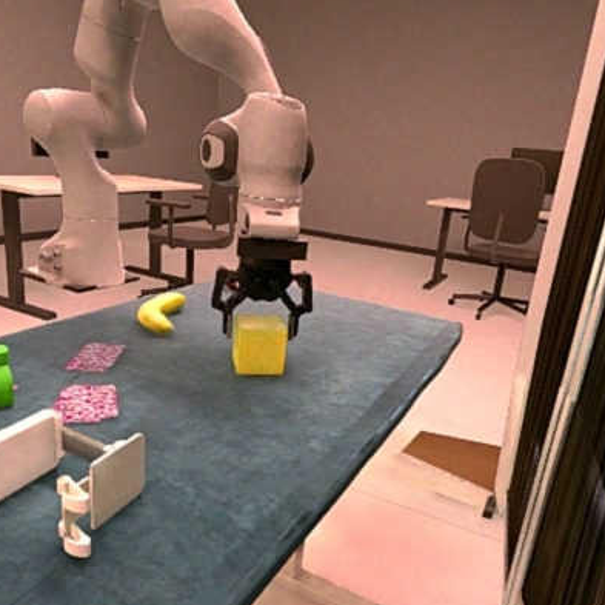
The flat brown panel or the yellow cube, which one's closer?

The yellow cube.

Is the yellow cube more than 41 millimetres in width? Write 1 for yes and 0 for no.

1

